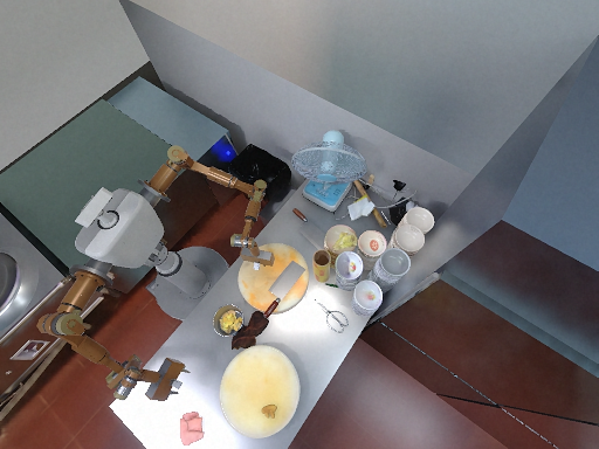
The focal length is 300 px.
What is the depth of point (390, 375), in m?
2.199
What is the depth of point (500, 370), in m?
1.027
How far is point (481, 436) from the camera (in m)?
2.028
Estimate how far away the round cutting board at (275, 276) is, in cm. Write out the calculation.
Actual size ≈ 37.2 cm
Edge pixels: (249, 303), (299, 253)
Size in pixels = sqrt((299 - 249)^2 + (303 - 253)^2) = 71 px
Distance from the camera = focal length * actual size / size in pixels = 300 * 37.2 / 71 = 157.2 cm
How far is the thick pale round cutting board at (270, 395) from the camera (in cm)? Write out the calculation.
Actual size ≈ 36.8 cm
Edge pixels: (222, 379), (297, 404)
Size in pixels = sqrt((297 - 222)^2 + (404 - 379)^2) = 79 px
Distance from the camera = focal length * actual size / size in pixels = 300 * 36.8 / 79 = 139.7 cm
